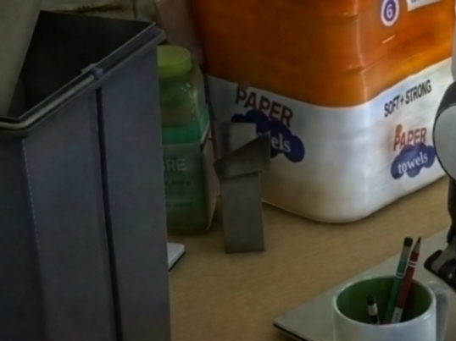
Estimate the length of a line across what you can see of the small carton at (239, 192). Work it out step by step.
Real size ~ 14.2 cm
Opposite edges: (239, 122), (239, 253)
Apparent size = 253 - 122 = 131 px
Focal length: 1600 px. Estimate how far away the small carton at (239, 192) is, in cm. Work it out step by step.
Depth = focal length * real size / apparent size = 1600 * 14.2 / 131 = 173.4 cm
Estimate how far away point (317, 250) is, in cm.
172.9
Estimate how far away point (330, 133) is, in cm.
172.7
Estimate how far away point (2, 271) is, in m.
1.225
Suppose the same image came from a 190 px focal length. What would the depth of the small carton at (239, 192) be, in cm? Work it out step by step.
Depth = focal length * real size / apparent size = 190 * 14.2 / 131 = 20.6 cm
